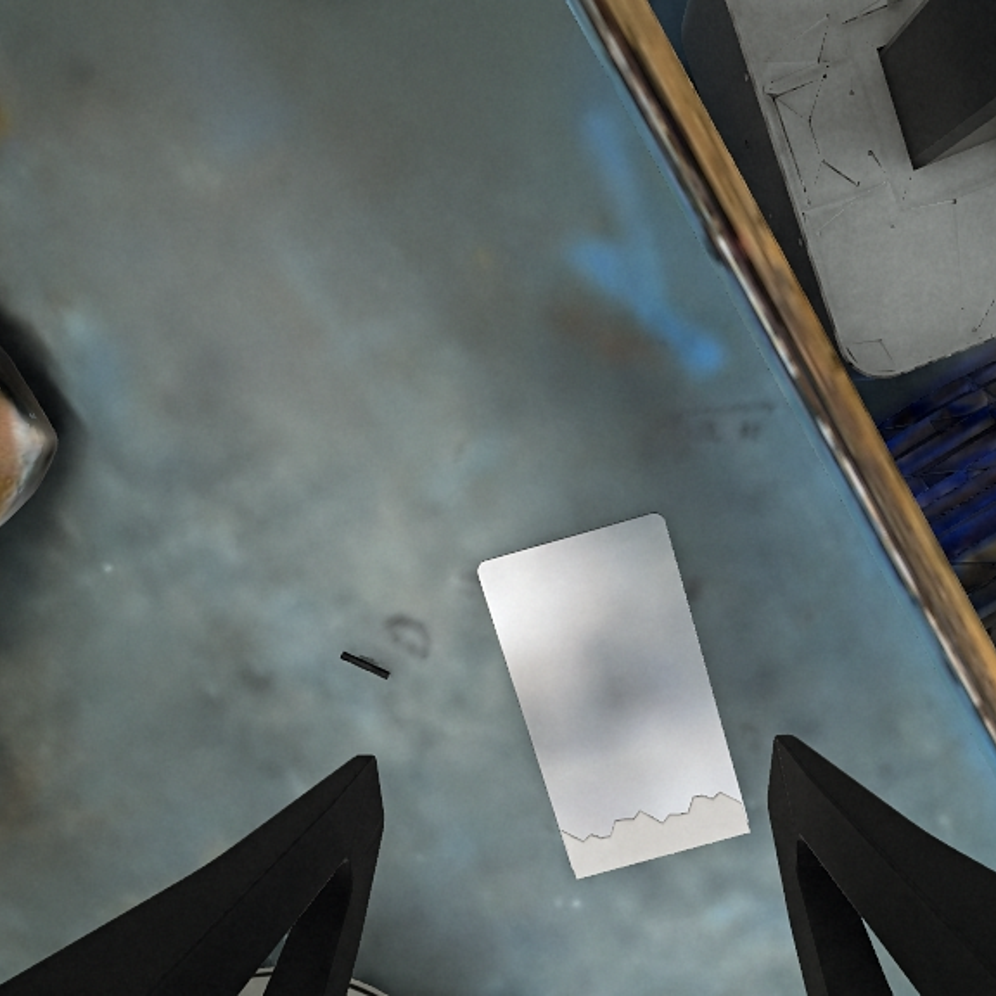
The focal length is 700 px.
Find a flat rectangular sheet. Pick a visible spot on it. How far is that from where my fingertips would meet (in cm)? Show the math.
Where the fingertips would meet: pixel (575, 777), depth: about 11.0 cm
Flat rectangular sheet: pixel (599, 645), depth: about 18.7 cm
Forward = object depth - fingertip depth = 18.7 - 11.0 = 7.7 cm
Right of the fingertips: about 0.4 cm
Down from the fingertips: about -0.4 cm
Total distance = sqrt(forward^2 + right^2 + down^2) = sqrt(7.7^2 + 0.4^2 + (-0.4)^2) = 7.7 cm
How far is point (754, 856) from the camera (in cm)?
19.7
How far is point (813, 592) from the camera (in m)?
0.187
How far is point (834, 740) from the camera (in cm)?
19.3
